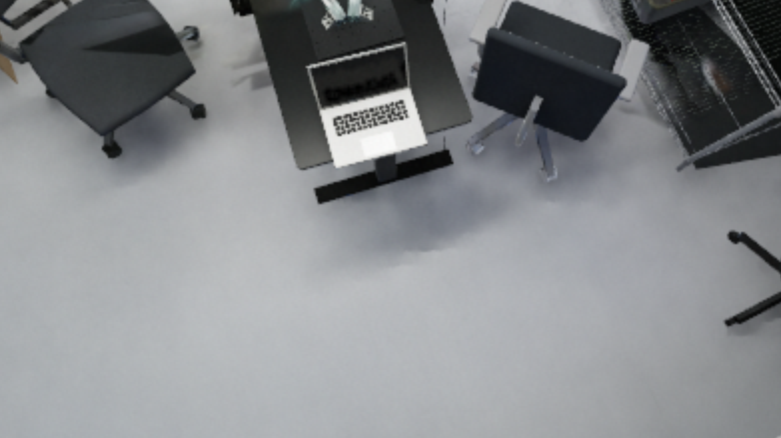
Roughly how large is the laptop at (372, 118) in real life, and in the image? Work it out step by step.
Real size ~ 33.9 cm
Edges: (355, 54), (383, 157)
Apparent size = sqrt((383 - 355)**2 + (157 - 54)**2) = 107 px
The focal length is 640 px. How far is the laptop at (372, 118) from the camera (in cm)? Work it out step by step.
Distance = focal length * real size / apparent size = 640 * 33.9 / 107 = 202.8 cm
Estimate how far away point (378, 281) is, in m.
2.677
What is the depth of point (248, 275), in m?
2.654
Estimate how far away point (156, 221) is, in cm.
269.6
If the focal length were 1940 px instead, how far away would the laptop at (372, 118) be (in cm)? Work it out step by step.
Distance = focal length * real size / apparent size = 1940 * 33.9 / 107 = 614.6 cm
